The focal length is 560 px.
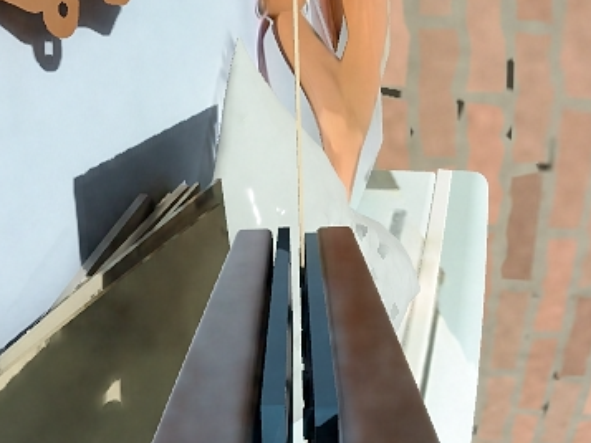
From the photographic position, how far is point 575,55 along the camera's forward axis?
792 mm

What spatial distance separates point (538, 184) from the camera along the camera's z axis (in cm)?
91.9

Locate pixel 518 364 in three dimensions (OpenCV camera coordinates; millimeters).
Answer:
(482, 311, 1124)

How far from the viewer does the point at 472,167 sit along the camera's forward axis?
3.100ft

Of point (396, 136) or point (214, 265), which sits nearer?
point (214, 265)

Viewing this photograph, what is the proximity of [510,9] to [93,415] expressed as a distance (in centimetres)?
84.1

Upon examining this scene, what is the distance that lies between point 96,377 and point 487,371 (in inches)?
44.81

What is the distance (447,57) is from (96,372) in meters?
0.824

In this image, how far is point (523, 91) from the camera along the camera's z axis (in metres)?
0.850

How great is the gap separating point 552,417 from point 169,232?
124.6 cm

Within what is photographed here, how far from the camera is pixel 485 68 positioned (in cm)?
85.2

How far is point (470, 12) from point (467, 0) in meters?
0.019

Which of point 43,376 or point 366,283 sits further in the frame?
point 43,376

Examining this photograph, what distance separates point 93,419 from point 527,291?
101.2cm

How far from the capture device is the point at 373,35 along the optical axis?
22.76 inches

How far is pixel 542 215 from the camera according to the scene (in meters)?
0.946

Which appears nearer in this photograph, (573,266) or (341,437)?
(341,437)

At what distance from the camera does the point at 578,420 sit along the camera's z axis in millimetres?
1154

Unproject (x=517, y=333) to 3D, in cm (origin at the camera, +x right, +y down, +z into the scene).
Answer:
(45.8, 23.2, 108.6)

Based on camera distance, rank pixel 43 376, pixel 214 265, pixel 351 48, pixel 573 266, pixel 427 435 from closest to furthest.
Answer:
pixel 427 435 → pixel 43 376 → pixel 214 265 → pixel 351 48 → pixel 573 266

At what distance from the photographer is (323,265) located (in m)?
0.078

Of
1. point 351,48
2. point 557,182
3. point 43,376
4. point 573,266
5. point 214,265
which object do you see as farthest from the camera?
point 573,266

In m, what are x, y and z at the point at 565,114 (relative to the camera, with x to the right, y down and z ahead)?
(0.446, -0.175, 0.845)
